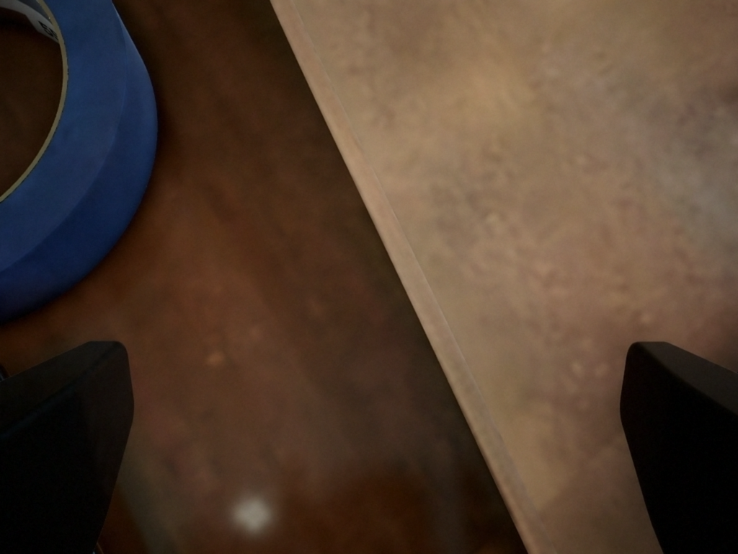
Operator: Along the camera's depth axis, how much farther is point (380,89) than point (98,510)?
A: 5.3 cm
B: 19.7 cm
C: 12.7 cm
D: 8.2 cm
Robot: C: 12.7 cm
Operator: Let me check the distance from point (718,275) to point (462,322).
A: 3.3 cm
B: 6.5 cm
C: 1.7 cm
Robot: B: 6.5 cm
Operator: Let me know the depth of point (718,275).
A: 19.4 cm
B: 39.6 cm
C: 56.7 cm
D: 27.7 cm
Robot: A: 19.4 cm
